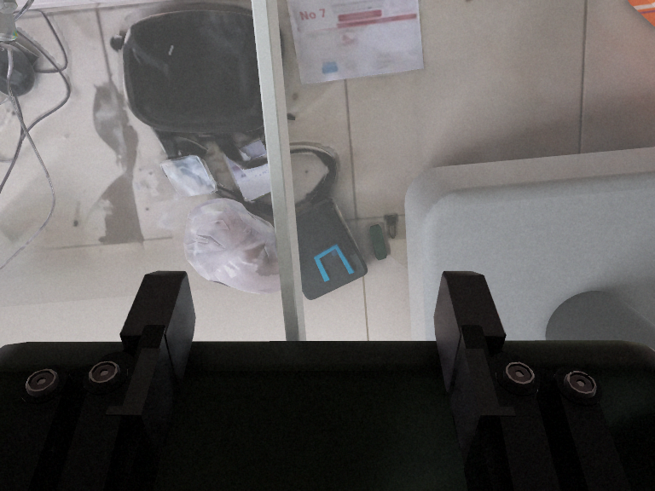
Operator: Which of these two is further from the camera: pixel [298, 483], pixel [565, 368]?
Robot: pixel [298, 483]
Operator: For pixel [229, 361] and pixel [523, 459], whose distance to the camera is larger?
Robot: pixel [229, 361]
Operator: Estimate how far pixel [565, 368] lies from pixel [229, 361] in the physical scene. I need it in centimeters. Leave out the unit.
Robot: 6.7
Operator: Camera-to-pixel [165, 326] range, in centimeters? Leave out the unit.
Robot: 10.3
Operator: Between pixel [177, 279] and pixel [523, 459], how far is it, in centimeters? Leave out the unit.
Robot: 7.2
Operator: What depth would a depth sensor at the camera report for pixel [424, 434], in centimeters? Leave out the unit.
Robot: 12.1
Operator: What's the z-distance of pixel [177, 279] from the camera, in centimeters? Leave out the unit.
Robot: 11.3
